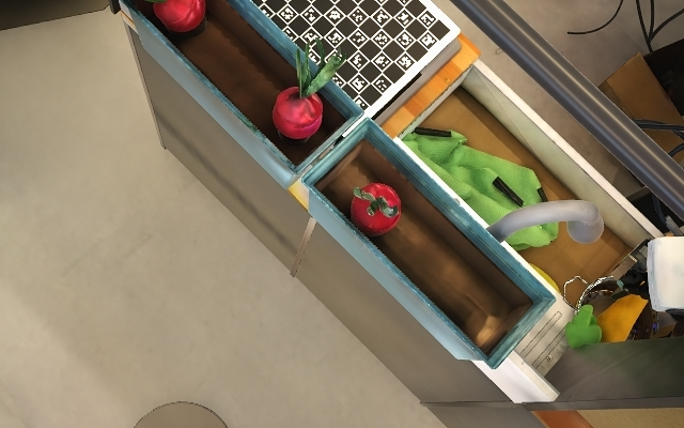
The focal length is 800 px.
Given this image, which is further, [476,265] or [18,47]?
[18,47]

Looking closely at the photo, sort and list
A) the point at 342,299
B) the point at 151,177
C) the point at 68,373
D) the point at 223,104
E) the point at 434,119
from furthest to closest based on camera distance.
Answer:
the point at 151,177 → the point at 68,373 → the point at 342,299 → the point at 434,119 → the point at 223,104

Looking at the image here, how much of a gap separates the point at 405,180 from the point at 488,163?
289 mm

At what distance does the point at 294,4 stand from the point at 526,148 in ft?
1.211

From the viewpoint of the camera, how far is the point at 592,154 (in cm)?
163.9

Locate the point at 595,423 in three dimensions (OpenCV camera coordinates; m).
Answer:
(0.288, 0.237, 0.912)

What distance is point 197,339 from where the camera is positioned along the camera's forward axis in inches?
57.43

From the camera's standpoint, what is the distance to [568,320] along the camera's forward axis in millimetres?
958

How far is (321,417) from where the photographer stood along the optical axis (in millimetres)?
1454

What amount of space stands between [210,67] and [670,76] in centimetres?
106.0

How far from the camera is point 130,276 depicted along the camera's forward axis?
1.470m

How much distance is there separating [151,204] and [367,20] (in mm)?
695

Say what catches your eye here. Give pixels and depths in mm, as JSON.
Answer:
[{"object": "red radish", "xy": [367, 205], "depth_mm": 790}, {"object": "teal planter", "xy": [435, 247], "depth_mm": 850}, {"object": "grey tap", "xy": [580, 226], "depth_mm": 812}]

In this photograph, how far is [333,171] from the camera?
82.6 cm

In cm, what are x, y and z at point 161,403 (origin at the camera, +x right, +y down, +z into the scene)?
(-32.0, 33.7, 142.6)

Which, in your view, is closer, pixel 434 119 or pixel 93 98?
pixel 434 119

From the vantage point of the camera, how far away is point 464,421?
1.291 meters

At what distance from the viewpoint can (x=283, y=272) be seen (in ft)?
4.941
